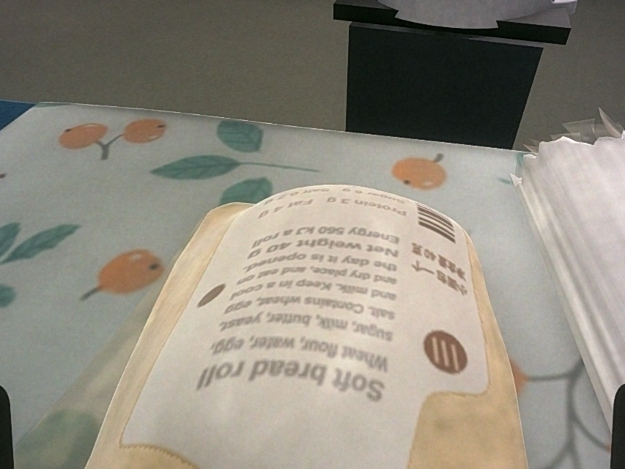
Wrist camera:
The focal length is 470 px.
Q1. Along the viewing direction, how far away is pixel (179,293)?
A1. I'd estimate 12 centimetres.

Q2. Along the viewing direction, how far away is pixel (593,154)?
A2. I'd estimate 15 centimetres.

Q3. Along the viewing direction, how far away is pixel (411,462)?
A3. I'd estimate 8 centimetres.

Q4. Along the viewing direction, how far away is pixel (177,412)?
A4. I'd estimate 8 centimetres.

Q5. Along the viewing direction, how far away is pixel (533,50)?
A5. I'd estimate 32 centimetres.

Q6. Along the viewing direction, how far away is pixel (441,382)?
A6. I'd estimate 8 centimetres.

